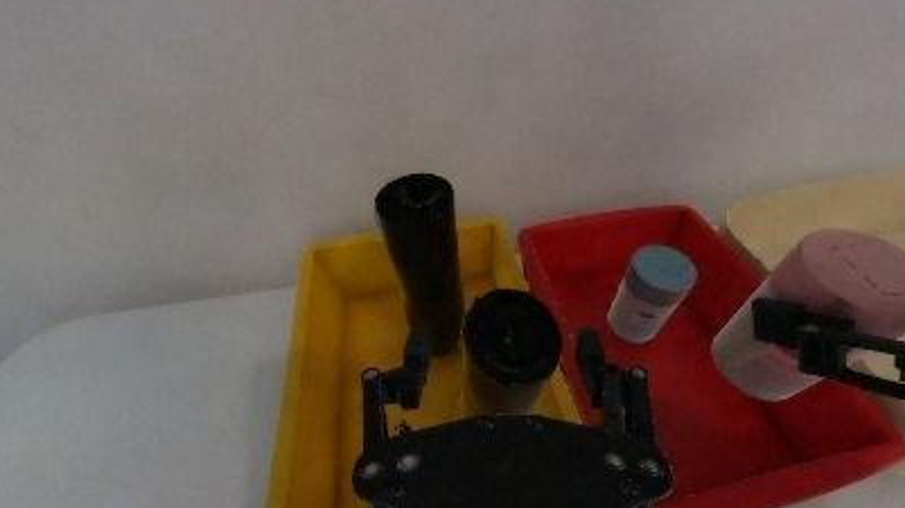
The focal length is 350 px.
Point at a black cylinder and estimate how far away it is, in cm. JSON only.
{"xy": [398, 213], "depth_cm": 19.5}
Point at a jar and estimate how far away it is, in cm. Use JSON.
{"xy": [624, 321], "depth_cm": 31.2}
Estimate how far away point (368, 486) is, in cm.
9.6
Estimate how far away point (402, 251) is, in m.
0.208
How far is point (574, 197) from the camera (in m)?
0.362
